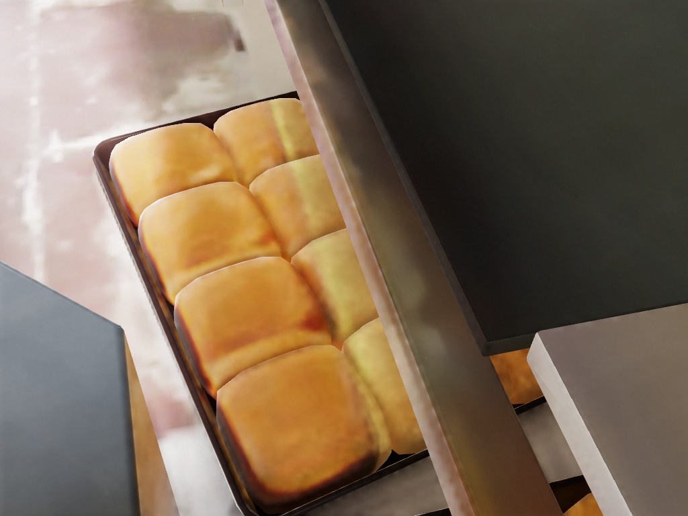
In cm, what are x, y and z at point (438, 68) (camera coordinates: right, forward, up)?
(5.2, 41.1, 10.5)

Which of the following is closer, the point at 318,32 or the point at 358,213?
the point at 358,213

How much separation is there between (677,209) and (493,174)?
8.5 centimetres

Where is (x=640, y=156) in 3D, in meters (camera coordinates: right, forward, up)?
(0.146, 0.367, 0.050)

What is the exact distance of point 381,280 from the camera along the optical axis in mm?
327

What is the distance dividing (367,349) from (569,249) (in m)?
0.196

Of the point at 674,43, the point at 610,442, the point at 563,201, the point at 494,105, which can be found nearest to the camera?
the point at 610,442

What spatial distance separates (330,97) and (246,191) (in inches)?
7.64

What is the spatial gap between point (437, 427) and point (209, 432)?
0.705 feet

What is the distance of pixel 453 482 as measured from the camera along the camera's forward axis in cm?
27.2

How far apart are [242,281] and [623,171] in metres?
0.262

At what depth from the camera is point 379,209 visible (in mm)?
351

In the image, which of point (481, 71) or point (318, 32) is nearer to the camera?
point (481, 71)

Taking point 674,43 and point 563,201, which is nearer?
point 563,201

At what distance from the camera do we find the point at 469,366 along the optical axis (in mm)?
293

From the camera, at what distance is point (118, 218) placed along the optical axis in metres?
0.576

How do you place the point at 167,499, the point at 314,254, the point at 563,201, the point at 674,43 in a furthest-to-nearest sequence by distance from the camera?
1. the point at 314,254
2. the point at 674,43
3. the point at 563,201
4. the point at 167,499

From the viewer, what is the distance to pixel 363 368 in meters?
0.483

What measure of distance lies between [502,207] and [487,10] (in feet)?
0.573

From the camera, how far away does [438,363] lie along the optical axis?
0.293 meters

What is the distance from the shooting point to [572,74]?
412 mm

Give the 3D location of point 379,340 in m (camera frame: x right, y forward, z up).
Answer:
(0.024, 0.488, -0.054)

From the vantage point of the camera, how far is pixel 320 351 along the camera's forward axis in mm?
485
